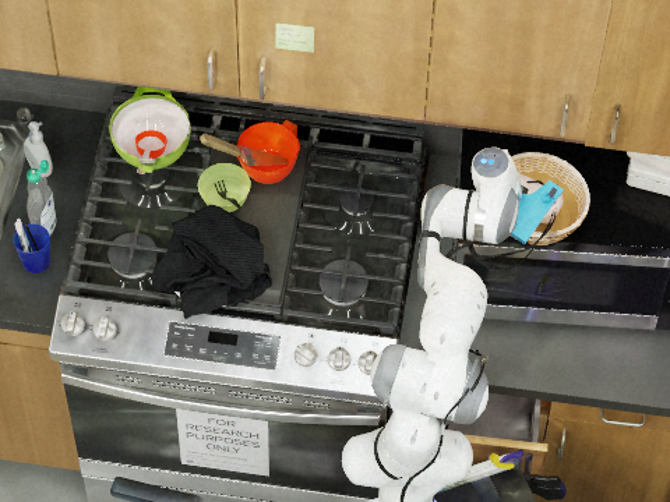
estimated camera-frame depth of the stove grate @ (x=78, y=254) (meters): 4.54
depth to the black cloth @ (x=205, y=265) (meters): 4.47
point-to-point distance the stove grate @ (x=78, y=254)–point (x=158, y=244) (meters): 0.18
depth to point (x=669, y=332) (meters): 4.55
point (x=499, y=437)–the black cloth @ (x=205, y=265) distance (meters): 0.76
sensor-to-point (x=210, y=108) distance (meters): 4.75
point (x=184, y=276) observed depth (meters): 4.48
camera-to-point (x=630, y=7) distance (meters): 3.84
